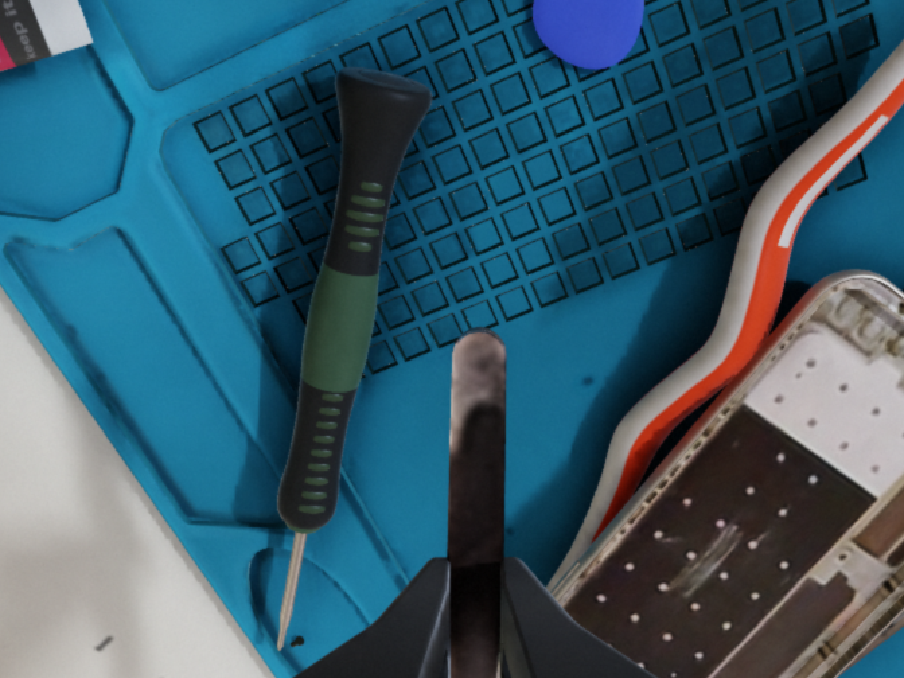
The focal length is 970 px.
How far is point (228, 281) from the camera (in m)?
0.20
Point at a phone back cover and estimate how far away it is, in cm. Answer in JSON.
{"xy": [780, 550], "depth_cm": 22.1}
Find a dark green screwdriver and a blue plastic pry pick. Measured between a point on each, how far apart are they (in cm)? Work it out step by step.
Dark green screwdriver: pixel (389, 104), depth: about 17.1 cm
Blue plastic pry pick: pixel (591, 7), depth: about 17.8 cm
Gap in the image plane: about 4.1 cm
Depth gap = 17.8 - 17.1 = 0.7 cm
Distance = sqrt(gap in the image plane^2 + depth gap^2) = sqrt(4.1^2 + 0.7^2) = 4.2 cm
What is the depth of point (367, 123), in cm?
17.4
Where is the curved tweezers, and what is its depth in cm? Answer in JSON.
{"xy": [479, 521], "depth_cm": 14.3}
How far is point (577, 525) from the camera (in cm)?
23.2
